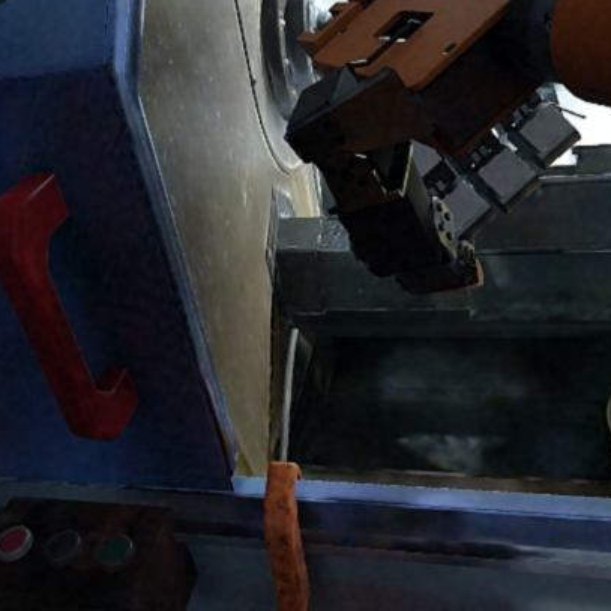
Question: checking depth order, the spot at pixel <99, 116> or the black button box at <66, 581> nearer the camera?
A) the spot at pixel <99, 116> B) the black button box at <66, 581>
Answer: A)

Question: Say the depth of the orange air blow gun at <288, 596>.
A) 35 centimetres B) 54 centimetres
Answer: B)

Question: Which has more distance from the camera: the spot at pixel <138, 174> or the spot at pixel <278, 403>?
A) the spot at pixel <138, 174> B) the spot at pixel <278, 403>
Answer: B)

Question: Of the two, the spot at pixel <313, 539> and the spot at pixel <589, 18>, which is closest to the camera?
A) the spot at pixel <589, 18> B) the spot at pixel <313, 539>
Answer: A)

